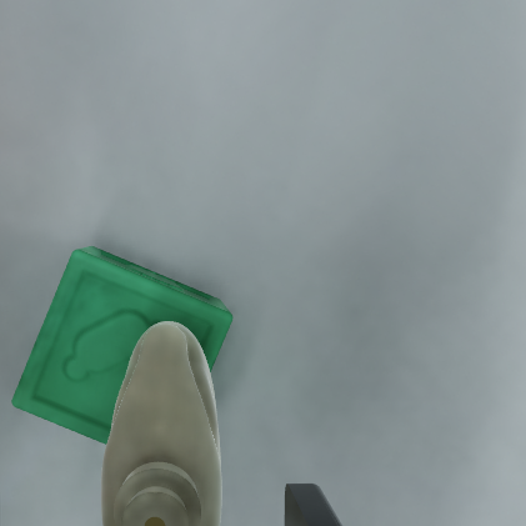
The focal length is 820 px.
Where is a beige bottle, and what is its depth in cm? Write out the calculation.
Position in the image: (184, 494)
Endpoints: (104, 455), (219, 455)
Size in pixels = 219 - 104 = 115 px
True size ≈ 2.6 cm
Distance from the camera = focal length * true size / size in pixels = 820 * 2.6 / 115 = 18.5 cm
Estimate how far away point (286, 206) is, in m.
0.30
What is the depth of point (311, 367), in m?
0.31
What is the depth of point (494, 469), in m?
0.31
